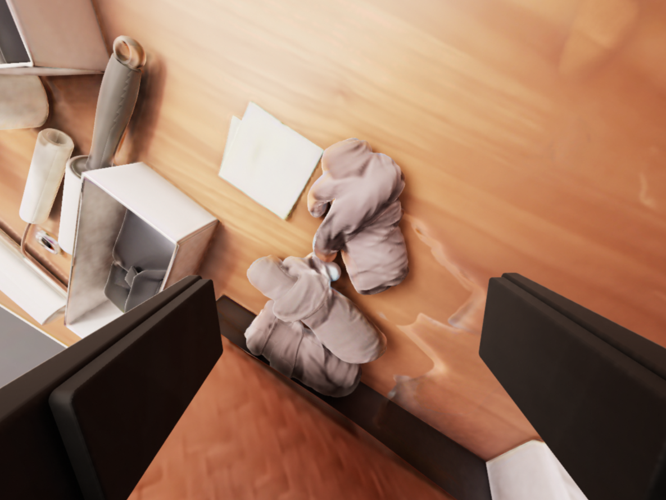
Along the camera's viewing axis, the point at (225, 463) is 0.139m out.
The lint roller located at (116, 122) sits 0.222m from the camera.
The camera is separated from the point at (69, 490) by 0.036m.
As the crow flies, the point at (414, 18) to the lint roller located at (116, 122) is 0.228m.
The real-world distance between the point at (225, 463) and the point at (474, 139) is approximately 0.231m.
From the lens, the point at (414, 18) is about 0.164m away.
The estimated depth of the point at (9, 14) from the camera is 0.200m.
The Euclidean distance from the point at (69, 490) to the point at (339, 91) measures 0.210m.
